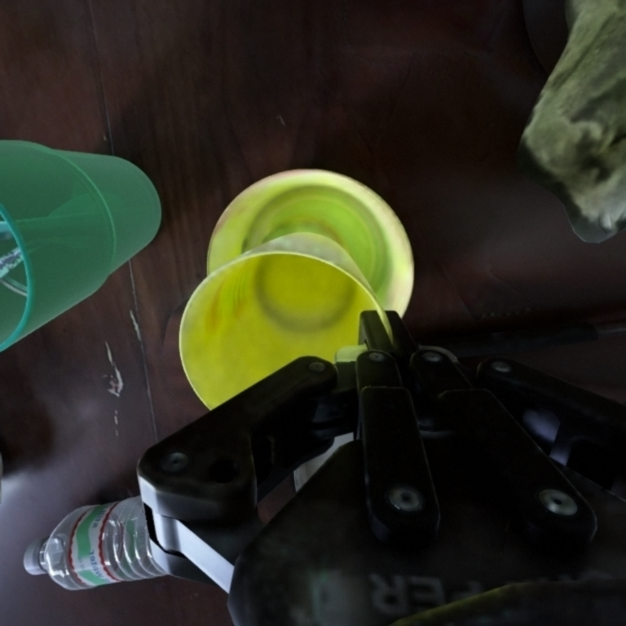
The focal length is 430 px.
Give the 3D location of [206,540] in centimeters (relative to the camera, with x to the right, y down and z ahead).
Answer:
(-2.0, 4.2, 7.9)

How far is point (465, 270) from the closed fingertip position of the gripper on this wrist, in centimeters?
14.1

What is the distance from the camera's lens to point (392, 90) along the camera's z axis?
24.9cm

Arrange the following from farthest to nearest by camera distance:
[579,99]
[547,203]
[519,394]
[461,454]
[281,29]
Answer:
[547,203] > [281,29] > [579,99] > [519,394] > [461,454]

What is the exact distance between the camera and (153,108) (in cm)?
26.4

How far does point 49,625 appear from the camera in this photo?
18.71 inches

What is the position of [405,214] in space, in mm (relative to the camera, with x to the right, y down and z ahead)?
(60, -63, 275)

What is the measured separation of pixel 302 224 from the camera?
27.9 centimetres

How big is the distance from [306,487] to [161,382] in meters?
0.28

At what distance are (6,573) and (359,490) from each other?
1.798ft

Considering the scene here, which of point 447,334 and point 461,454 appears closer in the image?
point 461,454

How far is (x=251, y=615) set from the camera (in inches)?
2.44

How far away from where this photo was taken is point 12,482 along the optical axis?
15.60 inches

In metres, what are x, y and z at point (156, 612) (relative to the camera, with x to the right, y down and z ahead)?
(-0.165, 0.316, 0.450)

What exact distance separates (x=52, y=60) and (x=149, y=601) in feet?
1.61

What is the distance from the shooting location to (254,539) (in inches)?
2.87

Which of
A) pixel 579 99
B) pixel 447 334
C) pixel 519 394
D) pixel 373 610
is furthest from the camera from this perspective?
pixel 447 334

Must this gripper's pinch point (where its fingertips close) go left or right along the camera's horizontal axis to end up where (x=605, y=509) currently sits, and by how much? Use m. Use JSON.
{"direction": "right", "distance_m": 0.028}

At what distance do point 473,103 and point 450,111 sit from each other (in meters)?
0.01

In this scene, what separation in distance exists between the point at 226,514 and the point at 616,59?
18.8cm

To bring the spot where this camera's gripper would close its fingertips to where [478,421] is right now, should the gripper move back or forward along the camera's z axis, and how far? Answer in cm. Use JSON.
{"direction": "back", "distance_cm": 8.1}

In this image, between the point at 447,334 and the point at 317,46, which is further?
the point at 447,334

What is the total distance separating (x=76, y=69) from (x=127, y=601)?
19.37 inches

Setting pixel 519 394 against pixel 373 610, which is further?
pixel 519 394

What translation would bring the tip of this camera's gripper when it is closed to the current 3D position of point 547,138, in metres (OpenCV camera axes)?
(0.063, -0.074, -0.011)

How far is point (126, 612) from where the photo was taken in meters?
0.46

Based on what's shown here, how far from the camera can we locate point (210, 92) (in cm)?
25.8
